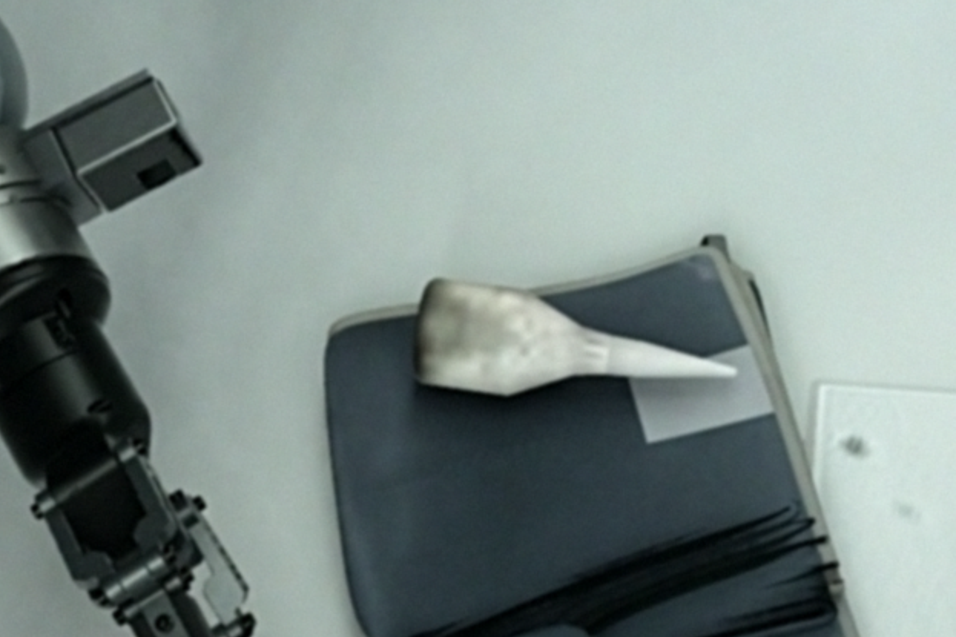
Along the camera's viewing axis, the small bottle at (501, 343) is 89.0 centimeters out.
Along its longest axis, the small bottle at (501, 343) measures 7.7 centimeters.
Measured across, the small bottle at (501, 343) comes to 4.3 centimeters.
